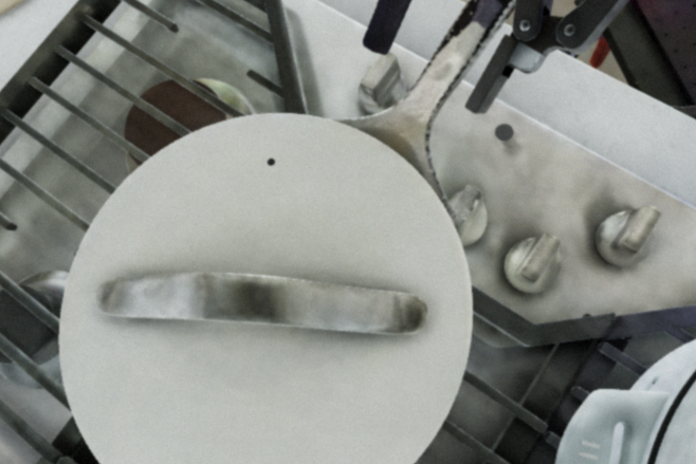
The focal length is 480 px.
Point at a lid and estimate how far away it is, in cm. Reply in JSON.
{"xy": [191, 294], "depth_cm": 20.5}
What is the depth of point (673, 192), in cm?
38.6
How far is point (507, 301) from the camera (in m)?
0.374
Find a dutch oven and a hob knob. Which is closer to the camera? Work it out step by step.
Dutch oven: at (588, 459), depth: about 21.3 cm
Hob knob: at (534, 264), depth: about 33.4 cm
Depths: 21.3 < 33.4
Closer to the camera: dutch oven
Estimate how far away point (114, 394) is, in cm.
22.6
